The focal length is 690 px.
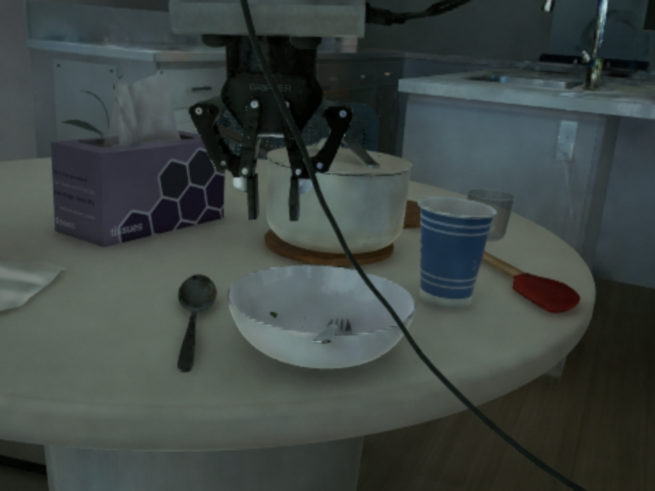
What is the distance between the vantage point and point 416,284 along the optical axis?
861 millimetres

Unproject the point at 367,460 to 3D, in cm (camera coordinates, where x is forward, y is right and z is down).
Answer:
(179.6, 10.6, 56.2)

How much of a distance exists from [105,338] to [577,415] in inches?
69.51

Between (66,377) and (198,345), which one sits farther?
(198,345)

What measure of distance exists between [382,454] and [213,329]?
1252 mm

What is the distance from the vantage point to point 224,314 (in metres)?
0.73

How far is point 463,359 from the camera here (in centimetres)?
66.4

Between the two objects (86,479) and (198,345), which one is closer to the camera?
(198,345)

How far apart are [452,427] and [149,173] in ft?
4.38

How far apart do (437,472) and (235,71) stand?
57.11 inches

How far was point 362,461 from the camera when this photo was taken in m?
1.79

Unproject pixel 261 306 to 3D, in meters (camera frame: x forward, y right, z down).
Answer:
(0.697, -0.066, 0.061)

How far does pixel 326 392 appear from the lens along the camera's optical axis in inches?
23.06

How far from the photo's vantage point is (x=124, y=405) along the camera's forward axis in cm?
54.5

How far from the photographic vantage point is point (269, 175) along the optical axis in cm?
93.7

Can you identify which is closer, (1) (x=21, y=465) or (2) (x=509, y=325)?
(2) (x=509, y=325)

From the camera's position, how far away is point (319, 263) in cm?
90.3

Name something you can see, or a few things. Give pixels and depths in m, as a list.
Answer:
- spatula (557, 295): 0.826 m
- silver spoon (198, 298): 0.754 m
- purple tissue box (176, 168): 0.988 m
